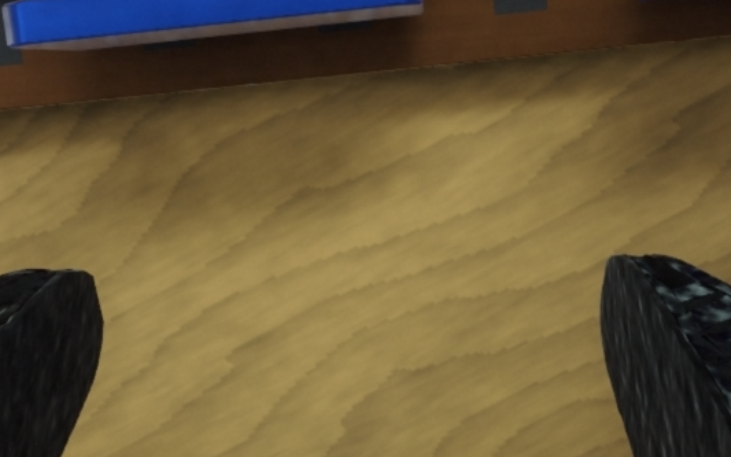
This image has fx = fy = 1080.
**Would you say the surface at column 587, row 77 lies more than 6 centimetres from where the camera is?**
yes

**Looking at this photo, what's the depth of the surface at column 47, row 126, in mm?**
roughly 136 millimetres

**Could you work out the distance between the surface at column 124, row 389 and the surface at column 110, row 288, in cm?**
roughly 1.3 centimetres

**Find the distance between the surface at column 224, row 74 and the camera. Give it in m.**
roughly 0.124 metres

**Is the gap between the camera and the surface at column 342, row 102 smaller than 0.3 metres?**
yes

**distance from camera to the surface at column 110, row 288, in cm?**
roughly 13.9 centimetres

